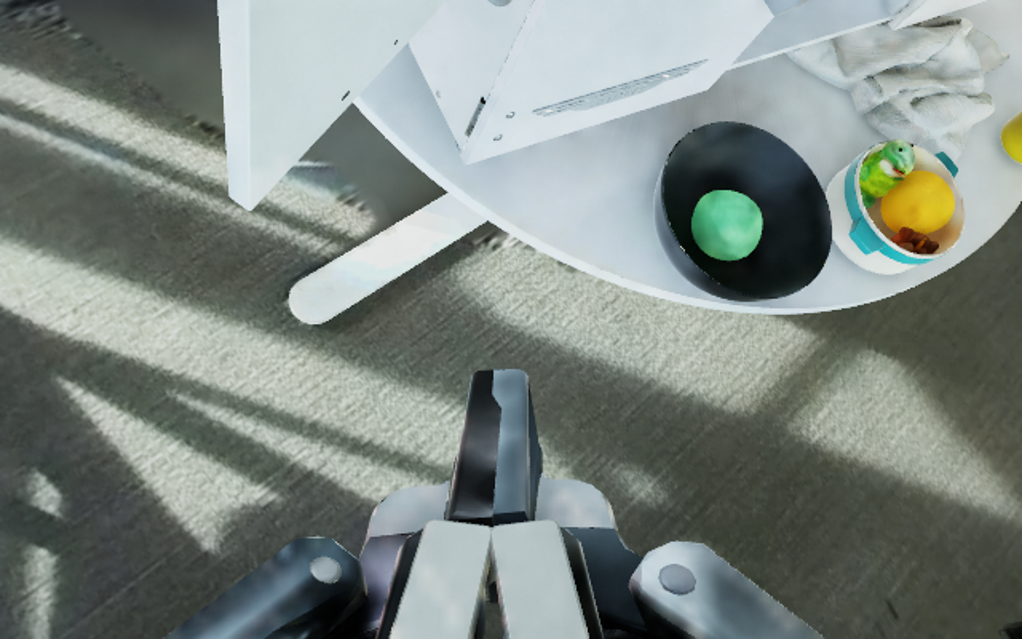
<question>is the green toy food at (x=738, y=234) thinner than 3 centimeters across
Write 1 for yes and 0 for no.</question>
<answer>0</answer>
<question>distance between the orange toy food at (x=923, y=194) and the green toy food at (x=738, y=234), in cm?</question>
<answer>21.5</answer>
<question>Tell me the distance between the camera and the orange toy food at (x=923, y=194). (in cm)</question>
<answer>78.3</answer>
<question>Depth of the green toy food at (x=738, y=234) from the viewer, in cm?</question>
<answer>71.0</answer>
